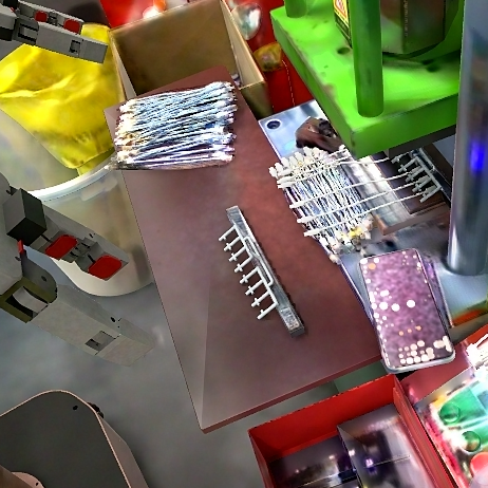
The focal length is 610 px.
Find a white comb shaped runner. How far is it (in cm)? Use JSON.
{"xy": [258, 256], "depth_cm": 78.7}
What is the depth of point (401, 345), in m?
0.69
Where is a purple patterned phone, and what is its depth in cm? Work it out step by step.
Pixel: (397, 313)
Edges: (371, 320), (437, 301)
Span in the image = √((437 − 371)² + (320 − 301)²) = 69 px
True span ≈ 7.9 cm
Distance = focal length × true span / span in the image = 610 × 7.9 / 69 = 69.8 cm
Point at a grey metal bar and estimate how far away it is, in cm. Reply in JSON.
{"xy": [285, 316], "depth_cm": 74.1}
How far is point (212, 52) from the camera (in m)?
1.50
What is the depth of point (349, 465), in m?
0.75
